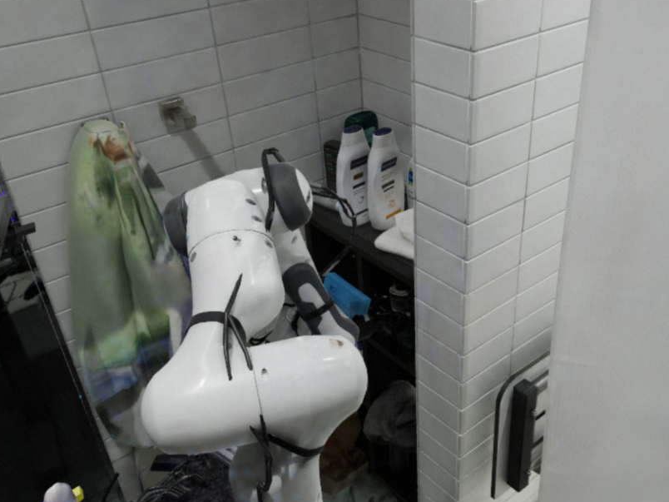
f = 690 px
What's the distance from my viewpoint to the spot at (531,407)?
In camera coordinates, the spot at (531,407) has a depth of 1.37 m.
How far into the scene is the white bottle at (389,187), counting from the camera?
The white bottle at (389,187) has a depth from the camera of 1.52 m.
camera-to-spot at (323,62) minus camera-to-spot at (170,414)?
The spot at (323,62) is farther from the camera than the spot at (170,414) by 0.84 m.
